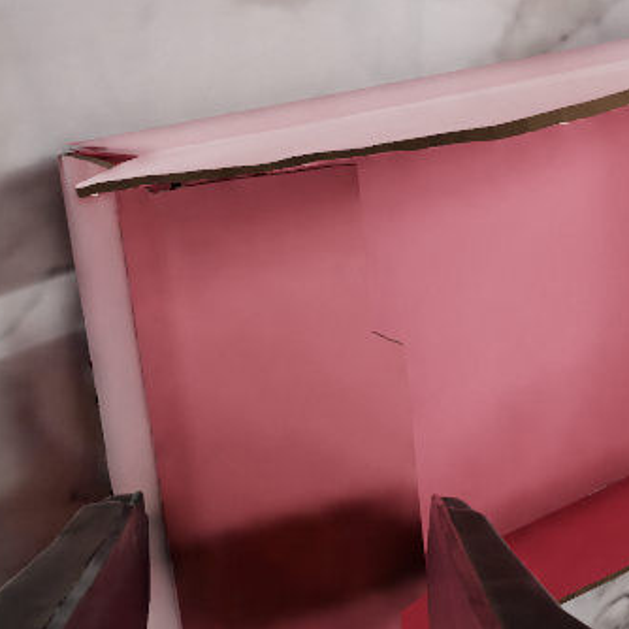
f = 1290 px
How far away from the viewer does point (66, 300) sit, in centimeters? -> Approximately 16.3 cm.
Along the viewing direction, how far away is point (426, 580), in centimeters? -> Approximately 15.3 cm.
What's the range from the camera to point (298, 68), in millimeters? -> Approximately 179 mm.
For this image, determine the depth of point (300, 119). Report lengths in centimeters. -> Approximately 15.6 cm.
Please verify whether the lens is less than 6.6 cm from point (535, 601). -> No.
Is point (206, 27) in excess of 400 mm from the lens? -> No.
